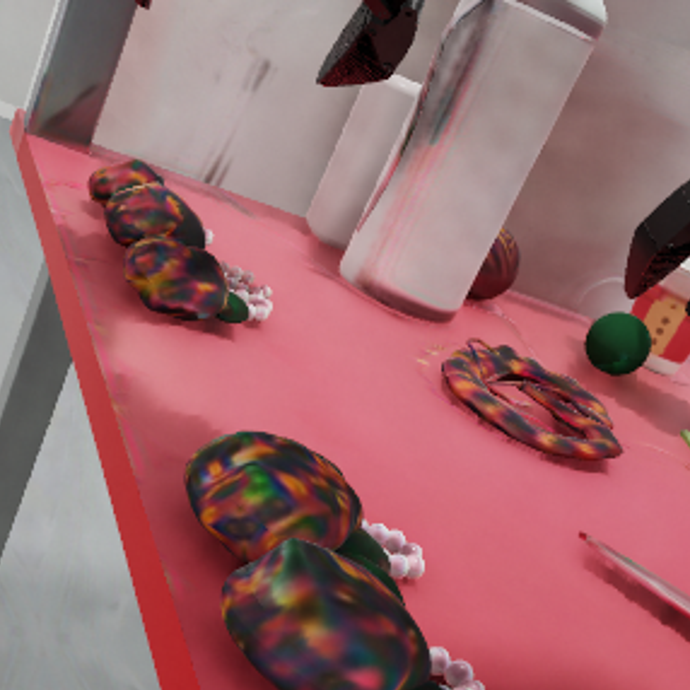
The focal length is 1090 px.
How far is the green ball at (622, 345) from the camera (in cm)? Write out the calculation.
Physical size ~ 4.4 cm
Opposite edges: (588, 328), (646, 357)
Size in the image = sqrt((646 - 588)**2 + (357 - 328)**2) = 65 px
Depth = focal length * physical size / size in the image = 1090 * 4.4 / 65 = 73.8 cm
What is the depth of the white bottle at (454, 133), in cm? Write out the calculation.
Physical size ~ 8.0 cm
Opposite edges: (410, 110), (528, 171)
Size in the image = sqrt((528 - 410)**2 + (171 - 110)**2) = 133 px
Depth = focal length * physical size / size in the image = 1090 * 8.0 / 133 = 65.6 cm
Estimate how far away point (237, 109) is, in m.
0.763
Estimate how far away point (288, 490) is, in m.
0.321
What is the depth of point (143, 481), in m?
0.354
